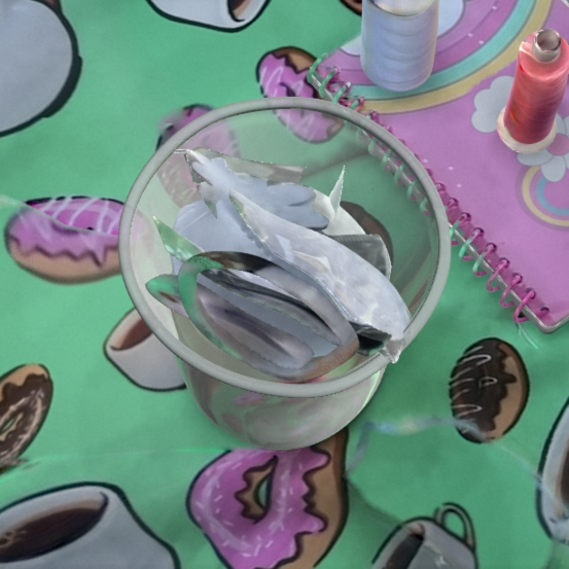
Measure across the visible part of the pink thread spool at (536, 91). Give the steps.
Real span ≈ 2.0 cm
Opposite edges: (512, 84), (562, 99)
Span in the image = √((562 − 512)² + (99 − 84)²) = 52 px
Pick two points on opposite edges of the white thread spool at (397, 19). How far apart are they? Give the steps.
Real span ≈ 2.9 cm
Opposite edges: (362, 18), (438, 21)
Span in the image = √((438 − 362)² + (21 − 18)²) = 76 px
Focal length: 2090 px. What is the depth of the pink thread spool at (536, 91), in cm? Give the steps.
Depth = focal length × real span ÷ span in the image = 2090 × 2.0 ÷ 52 = 80.4 cm
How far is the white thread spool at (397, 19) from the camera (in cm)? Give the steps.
Depth = focal length × real span ÷ span in the image = 2090 × 2.9 ÷ 76 = 79.8 cm
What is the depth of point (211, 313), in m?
0.670
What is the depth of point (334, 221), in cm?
73.9
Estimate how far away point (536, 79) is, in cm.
77.7
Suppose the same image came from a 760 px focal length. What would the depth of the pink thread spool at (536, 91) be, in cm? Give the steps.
Depth = focal length × real span ÷ span in the image = 760 × 2.0 ÷ 52 = 29.2 cm
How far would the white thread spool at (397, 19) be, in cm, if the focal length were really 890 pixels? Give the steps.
Depth = focal length × real span ÷ span in the image = 890 × 2.9 ÷ 76 = 34.0 cm
